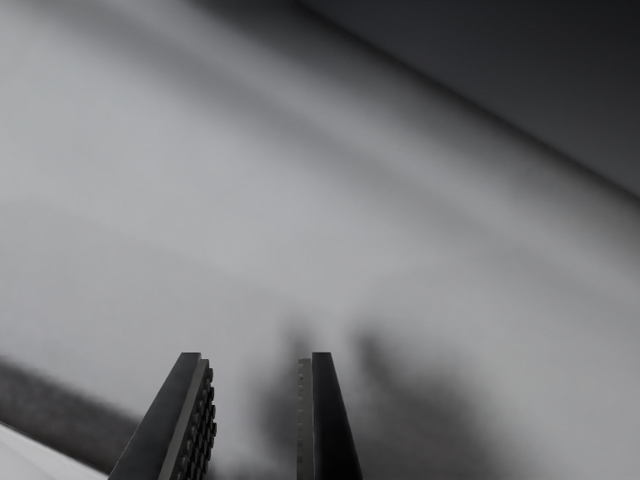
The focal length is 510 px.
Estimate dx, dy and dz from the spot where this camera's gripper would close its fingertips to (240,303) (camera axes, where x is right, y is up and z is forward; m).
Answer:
(-0.021, 0.010, 0.109)

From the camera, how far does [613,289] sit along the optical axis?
213mm

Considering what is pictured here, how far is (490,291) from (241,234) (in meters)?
0.110

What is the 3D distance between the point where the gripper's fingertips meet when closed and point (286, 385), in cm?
11.4

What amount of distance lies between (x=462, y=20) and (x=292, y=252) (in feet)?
0.398

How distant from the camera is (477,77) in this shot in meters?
0.175

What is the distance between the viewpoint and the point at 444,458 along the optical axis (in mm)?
228

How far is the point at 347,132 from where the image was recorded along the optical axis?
218 mm

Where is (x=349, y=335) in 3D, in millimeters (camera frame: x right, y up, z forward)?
(13, -42, 227)

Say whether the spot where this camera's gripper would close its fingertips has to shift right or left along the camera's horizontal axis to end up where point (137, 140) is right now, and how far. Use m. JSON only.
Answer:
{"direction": "left", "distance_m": 0.067}

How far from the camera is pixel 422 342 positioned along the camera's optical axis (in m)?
0.224

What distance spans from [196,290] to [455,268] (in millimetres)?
116

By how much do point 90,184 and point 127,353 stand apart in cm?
8.2

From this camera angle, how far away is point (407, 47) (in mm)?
186

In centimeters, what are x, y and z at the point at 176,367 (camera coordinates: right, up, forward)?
(-3.2, -2.9, 11.4)

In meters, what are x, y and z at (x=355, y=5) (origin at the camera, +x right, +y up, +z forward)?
(0.012, 0.079, 0.174)

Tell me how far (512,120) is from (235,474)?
0.199 m

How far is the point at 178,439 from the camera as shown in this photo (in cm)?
9.4

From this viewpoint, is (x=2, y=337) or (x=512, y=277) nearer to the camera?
(x=512, y=277)

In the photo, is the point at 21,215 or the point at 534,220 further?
the point at 21,215

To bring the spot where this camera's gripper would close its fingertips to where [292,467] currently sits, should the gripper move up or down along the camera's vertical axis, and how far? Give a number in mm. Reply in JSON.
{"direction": "down", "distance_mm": 67}

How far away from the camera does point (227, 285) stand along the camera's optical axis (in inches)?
9.10

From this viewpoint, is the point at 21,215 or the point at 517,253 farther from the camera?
the point at 21,215

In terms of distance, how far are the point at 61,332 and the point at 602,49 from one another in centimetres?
24.4

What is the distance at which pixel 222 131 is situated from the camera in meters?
0.224
